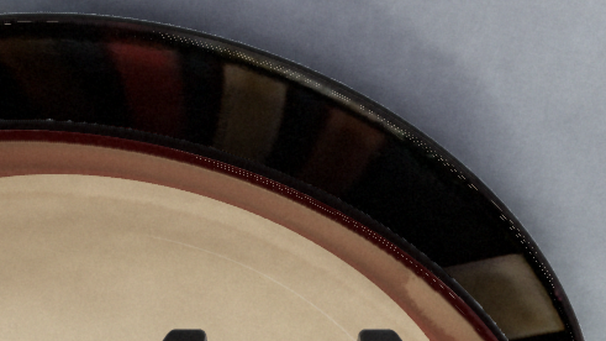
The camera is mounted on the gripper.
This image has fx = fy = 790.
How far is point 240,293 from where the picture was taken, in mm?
roughly 177 millimetres
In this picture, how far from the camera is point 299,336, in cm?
roughly 18 centimetres
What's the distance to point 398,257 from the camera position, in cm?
roughly 14 centimetres
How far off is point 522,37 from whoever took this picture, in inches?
roughly 6 inches
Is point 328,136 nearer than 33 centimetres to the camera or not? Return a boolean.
true
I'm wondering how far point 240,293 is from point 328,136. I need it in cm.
roughly 5 centimetres
